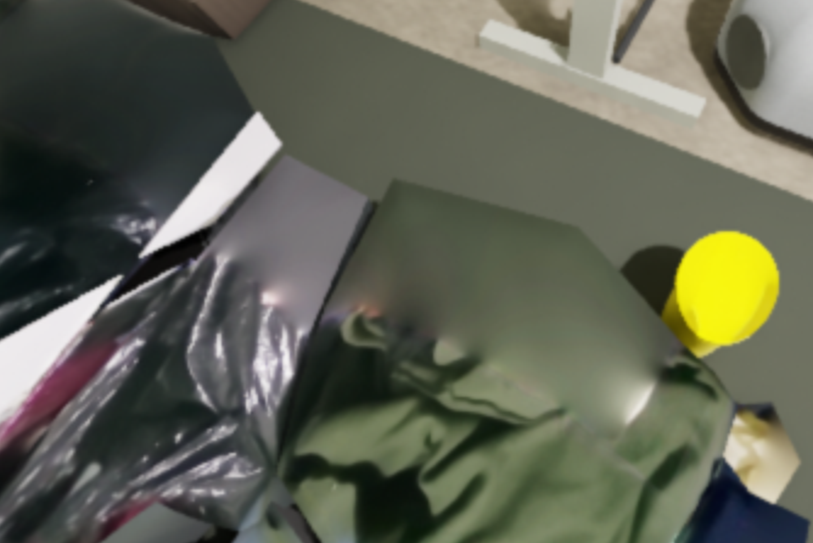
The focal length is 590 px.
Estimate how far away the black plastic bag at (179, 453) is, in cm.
77.4
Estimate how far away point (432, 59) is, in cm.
133.0
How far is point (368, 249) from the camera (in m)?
0.907
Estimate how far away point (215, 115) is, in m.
1.008
